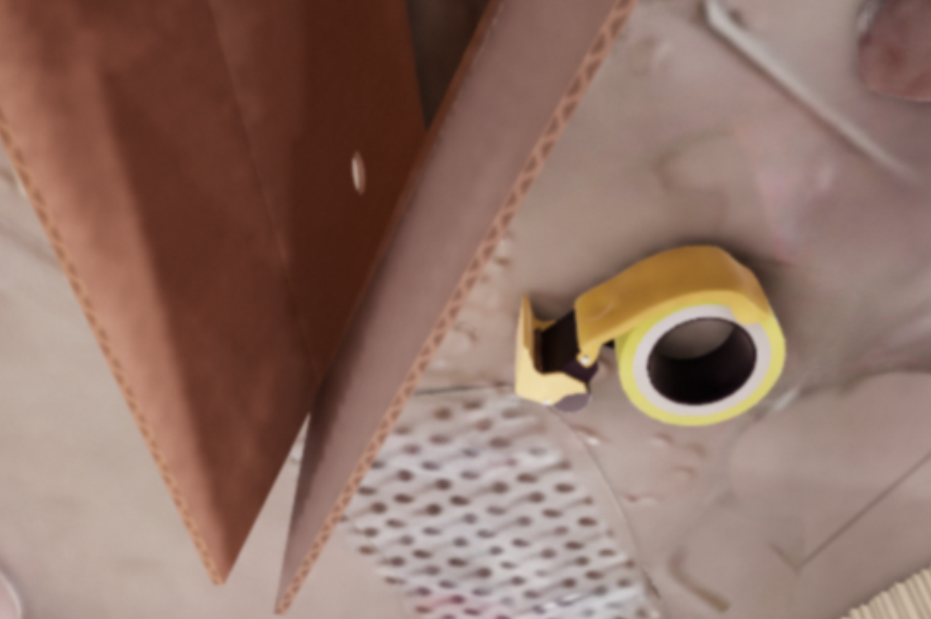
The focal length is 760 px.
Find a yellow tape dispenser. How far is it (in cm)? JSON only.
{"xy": [646, 303], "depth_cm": 46.2}
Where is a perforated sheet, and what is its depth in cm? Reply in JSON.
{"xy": [471, 551], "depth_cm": 67.1}
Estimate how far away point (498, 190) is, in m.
0.132
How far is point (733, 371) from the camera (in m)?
0.517
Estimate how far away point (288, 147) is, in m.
0.233
